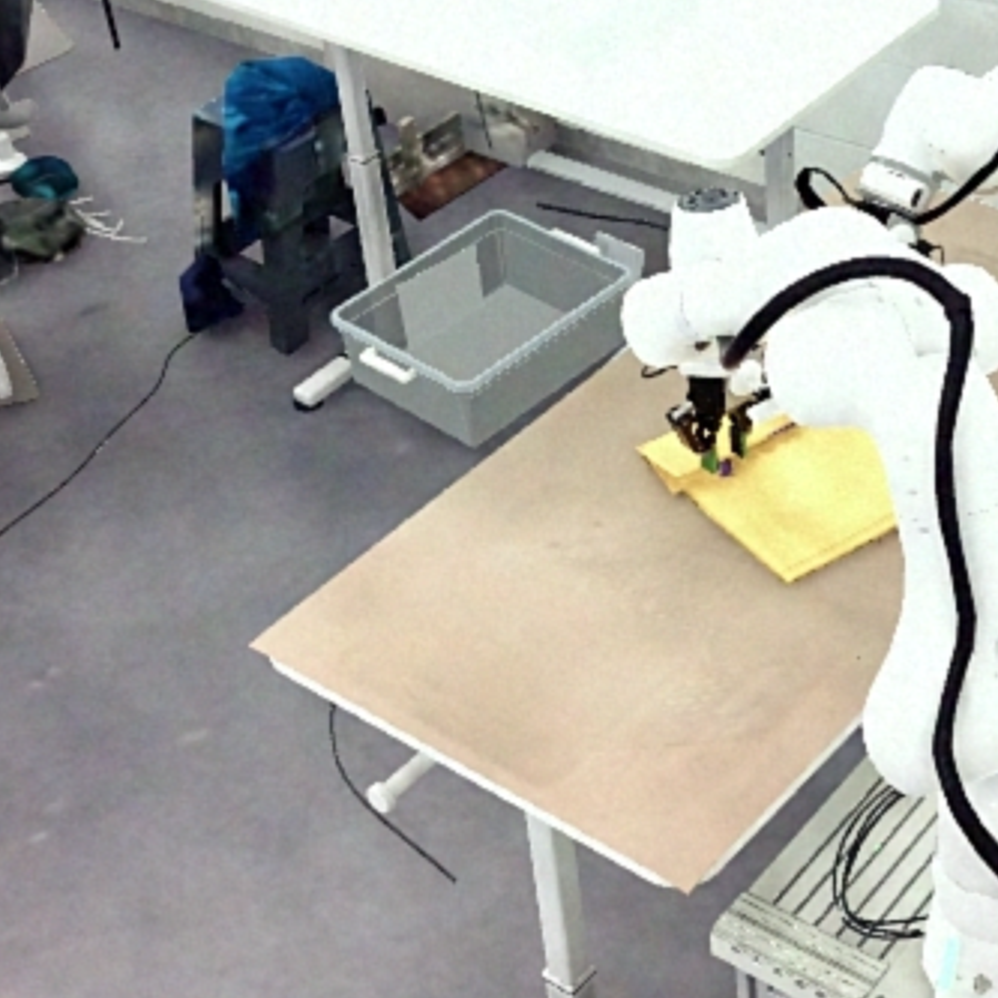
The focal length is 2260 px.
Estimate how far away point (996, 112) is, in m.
2.514
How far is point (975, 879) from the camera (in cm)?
204.4
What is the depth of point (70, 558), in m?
4.033
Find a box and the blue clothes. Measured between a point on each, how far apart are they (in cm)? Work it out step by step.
Box: at (487, 298), depth ≈ 459.3 cm
Blue clothes: at (295, 103), depth ≈ 427.6 cm
Gap in the image plane ≈ 49.7 cm
Depth gap = 459.3 - 427.6 = 31.7 cm
Distance = sqrt(gap in the image plane^2 + depth gap^2) = sqrt(49.7^2 + 31.7^2) = 58.9 cm
